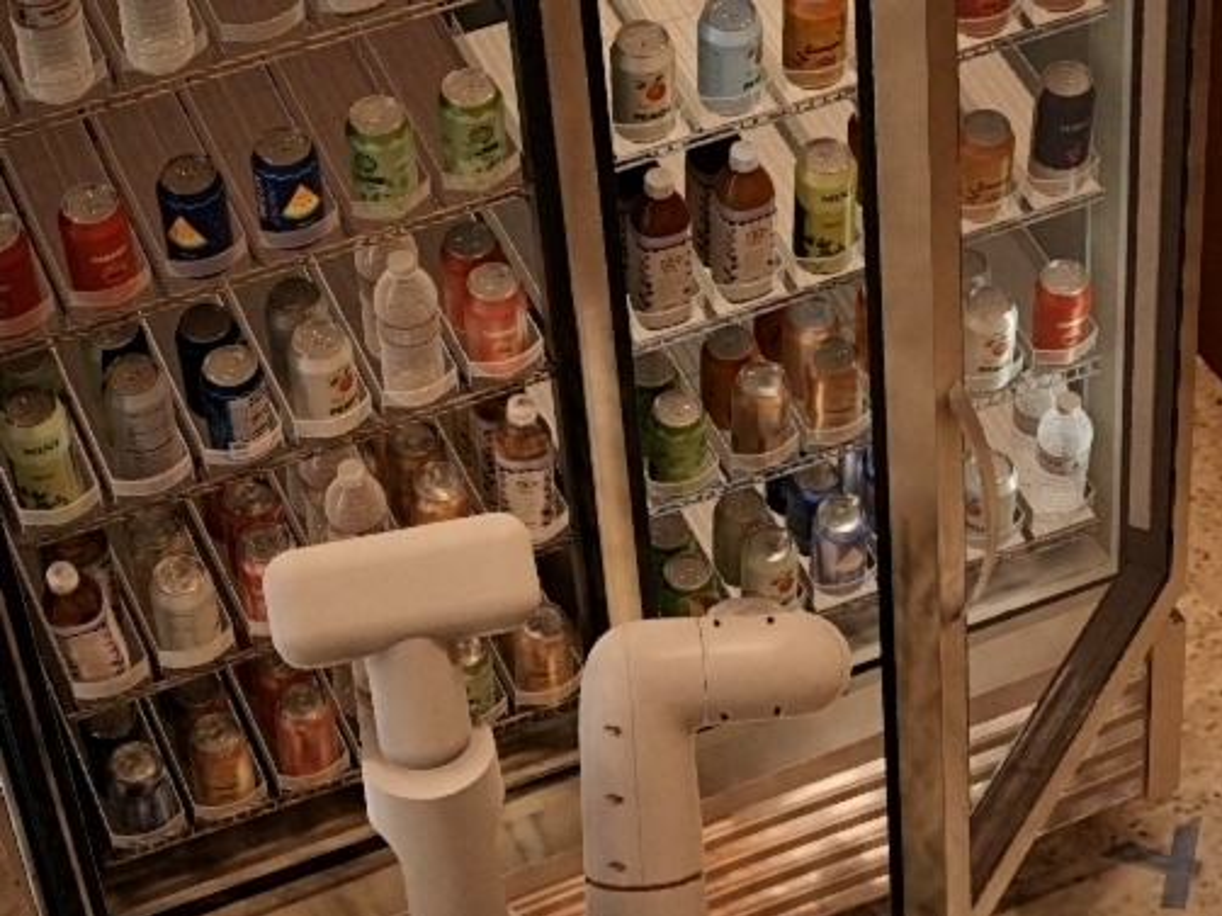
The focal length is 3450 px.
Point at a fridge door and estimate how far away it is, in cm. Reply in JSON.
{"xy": [1004, 336], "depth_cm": 331.6}
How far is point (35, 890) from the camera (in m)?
3.61
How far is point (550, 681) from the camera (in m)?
3.92
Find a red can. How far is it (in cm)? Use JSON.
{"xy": [86, 249], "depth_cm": 328.2}
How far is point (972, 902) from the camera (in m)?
3.74
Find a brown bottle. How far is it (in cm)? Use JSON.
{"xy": [66, 620], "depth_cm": 351.9}
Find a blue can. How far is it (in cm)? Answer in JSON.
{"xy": [151, 793], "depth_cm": 374.2}
